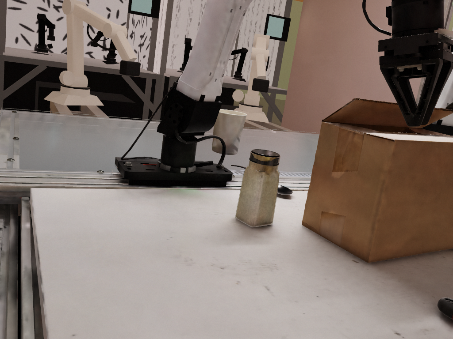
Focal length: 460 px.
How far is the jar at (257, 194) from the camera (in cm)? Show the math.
True span ≈ 10.3 cm
Edge pixels: (252, 227), (264, 156)
Span in the image = √((264 - 252)² + (227 - 156)²) = 72 px
Depth = focal length · true span / span in the image = 460 · 10.3 / 72 = 65.8 cm
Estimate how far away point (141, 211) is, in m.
0.648
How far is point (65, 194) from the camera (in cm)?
66.8
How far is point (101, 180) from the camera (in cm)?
75.9
